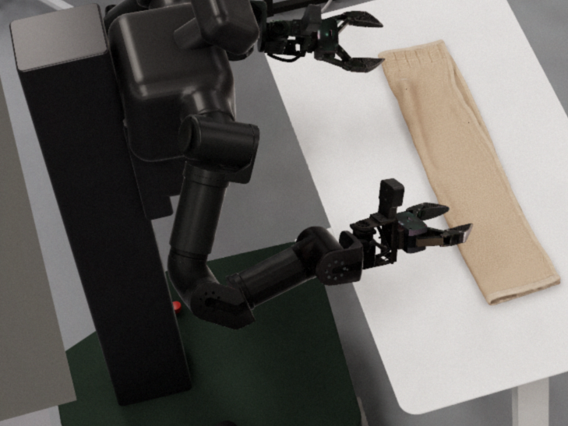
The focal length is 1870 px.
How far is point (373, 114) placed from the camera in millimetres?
4310

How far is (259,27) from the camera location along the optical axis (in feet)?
13.69

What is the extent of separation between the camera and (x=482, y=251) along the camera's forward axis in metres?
4.00

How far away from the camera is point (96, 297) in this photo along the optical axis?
4.11 meters

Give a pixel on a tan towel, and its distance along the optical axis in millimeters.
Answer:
(470, 183), 4130 millimeters

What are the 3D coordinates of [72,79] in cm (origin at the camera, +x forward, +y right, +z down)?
(361.9, -40.7, -25.7)

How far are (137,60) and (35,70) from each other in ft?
0.68

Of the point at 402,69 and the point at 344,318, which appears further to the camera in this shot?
the point at 344,318

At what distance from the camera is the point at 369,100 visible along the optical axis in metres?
4.34

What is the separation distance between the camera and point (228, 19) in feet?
11.80

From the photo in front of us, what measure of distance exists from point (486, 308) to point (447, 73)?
0.68m

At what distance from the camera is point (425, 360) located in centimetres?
384.4

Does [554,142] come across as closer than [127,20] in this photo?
No

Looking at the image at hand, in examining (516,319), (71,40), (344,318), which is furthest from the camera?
(344,318)

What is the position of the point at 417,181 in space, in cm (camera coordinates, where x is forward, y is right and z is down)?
(416.4, 29.7, -7.1)

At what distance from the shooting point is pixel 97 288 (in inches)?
161.15

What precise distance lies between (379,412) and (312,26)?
113.8 centimetres

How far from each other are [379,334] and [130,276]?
0.58 m
